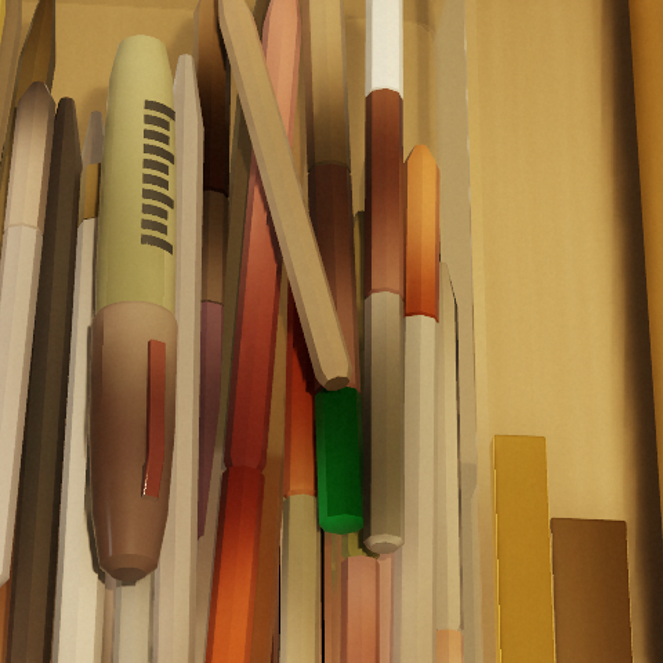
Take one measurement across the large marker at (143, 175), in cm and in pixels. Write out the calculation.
Physical span ≈ 1.8 cm
Edges: (101, 174), (176, 176)
Span in the image = √((176 - 101)² + (176 - 174)²) = 75 px
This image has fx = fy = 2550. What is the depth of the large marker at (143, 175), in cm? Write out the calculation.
Depth = focal length × physical span / span in the image = 2550 × 1.8 / 75 = 61.2 cm
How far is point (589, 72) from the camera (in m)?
0.707
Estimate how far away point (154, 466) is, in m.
0.570
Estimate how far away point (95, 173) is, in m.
0.624
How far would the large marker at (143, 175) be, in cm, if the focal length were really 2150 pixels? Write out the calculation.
Depth = focal length × physical span / span in the image = 2150 × 1.8 / 75 = 51.6 cm
